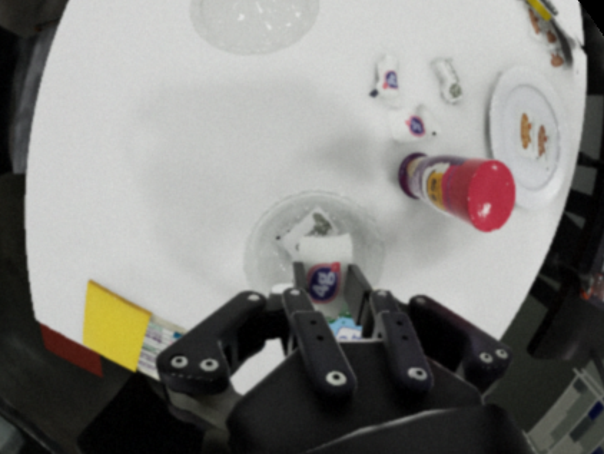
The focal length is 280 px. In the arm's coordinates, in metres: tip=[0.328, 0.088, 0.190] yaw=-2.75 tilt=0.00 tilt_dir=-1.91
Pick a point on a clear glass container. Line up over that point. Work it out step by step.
Clear glass container: at (234, 16)
Where the gripper would land: (307, 231)
Offset right in the picture ~ -0.075 m
Offset up in the picture ~ 0.203 m
Picture right, in the arm's axes = (cos(yaw), sin(yaw)) = (cos(-2.75), sin(-2.75)) = (-0.924, -0.382)
Picture up, in the arm's axes = (-sin(yaw), cos(yaw)) = (0.382, -0.924)
Move = offset right * picture right + offset up * picture up = -0.075 * (-0.924, -0.382) + 0.203 * (0.382, -0.924) = (0.147, -0.159) m
Goal = tip + move = (0.328, 0.088) + (0.147, -0.159) = (0.475, -0.071) m
Length of the move = sqrt(0.147**2 + (-0.159)**2) = 0.217 m
Lined up to begin with (within 0.02 m)? 0.217 >= 0.02, so no
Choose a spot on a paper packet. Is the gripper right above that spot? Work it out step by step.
Paper packet: at (388, 95)
Where the gripper would land: (307, 231)
Offset right in the picture ~ 0.071 m
Offset up in the picture ~ 0.140 m
Picture right, in the arm's axes = (cos(yaw), sin(yaw)) = (cos(-2.75), sin(-2.75)) = (-0.924, -0.382)
Picture up, in the arm's axes = (-sin(yaw), cos(yaw)) = (0.382, -0.924)
Move = offset right * picture right + offset up * picture up = 0.071 * (-0.924, -0.382) + 0.140 * (0.382, -0.924) = (-0.012, -0.156) m
Goal = tip + move = (0.328, 0.088) + (-0.012, -0.156) = (0.316, -0.068) m
Length of the move = sqrt((-0.012)**2 + (-0.156)**2) = 0.156 m
Lined up (within 0.02 m)? 0.156 >= 0.02, so no
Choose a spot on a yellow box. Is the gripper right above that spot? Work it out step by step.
Yellow box: at (113, 338)
Where the gripper would land: (307, 231)
Offset right in the picture ~ -0.245 m
Offset up in the picture ~ -0.163 m
Picture right, in the arm's axes = (cos(yaw), sin(yaw)) = (cos(-2.75), sin(-2.75)) = (-0.924, -0.382)
Picture up, in the arm's axes = (-sin(yaw), cos(yaw)) = (0.382, -0.924)
Move = offset right * picture right + offset up * picture up = -0.245 * (-0.924, -0.382) + (-0.163) * (0.382, -0.924) = (0.164, 0.244) m
Goal = tip + move = (0.328, 0.088) + (0.164, 0.244) = (0.492, 0.332) m
Length of the move = sqrt(0.164**2 + 0.244**2) = 0.294 m
Lined up (within 0.02 m)? 0.294 >= 0.02, so no
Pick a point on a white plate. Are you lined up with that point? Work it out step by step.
White plate: at (528, 95)
Where the gripper would land: (307, 231)
Offset right in the picture ~ 0.287 m
Offset up in the picture ~ 0.203 m
Picture right, in the arm's axes = (cos(yaw), sin(yaw)) = (cos(-2.75), sin(-2.75)) = (-0.924, -0.382)
Picture up, in the arm's axes = (-sin(yaw), cos(yaw)) = (0.382, -0.924)
Move = offset right * picture right + offset up * picture up = 0.287 * (-0.924, -0.382) + 0.203 * (0.382, -0.924) = (-0.188, -0.297) m
Goal = tip + move = (0.328, 0.088) + (-0.188, -0.297) = (0.140, -0.209) m
Length of the move = sqrt((-0.188)**2 + (-0.297)**2) = 0.352 m
Lined up (within 0.02 m)? 0.352 >= 0.02, so no
